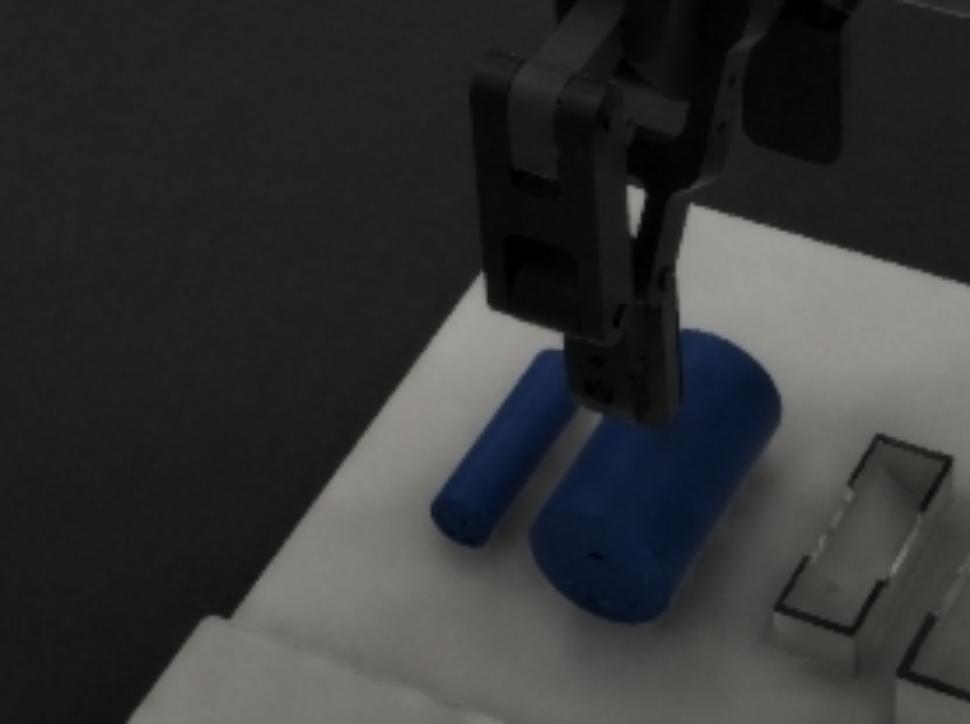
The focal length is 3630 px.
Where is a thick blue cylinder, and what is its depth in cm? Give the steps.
Location: (653, 487)
Edge pixels: (574, 602), (743, 350)
Apparent span = √((743 - 574)² + (602 - 350)²) = 303 px
Actual span ≈ 6.6 cm
Depth = focal length · actual span / apparent span = 3630 · 6.6 / 303 = 79.1 cm
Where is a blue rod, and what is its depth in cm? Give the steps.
Location: (488, 480)
Edge pixels: (483, 429), (538, 467)
Apparent span = √((538 - 483)² + (467 - 429)²) = 67 px
Actual span ≈ 1.5 cm
Depth = focal length · actual span / apparent span = 3630 · 1.5 / 67 = 81.3 cm
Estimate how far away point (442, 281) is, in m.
0.867
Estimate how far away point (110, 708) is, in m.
0.777
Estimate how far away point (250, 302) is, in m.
0.868
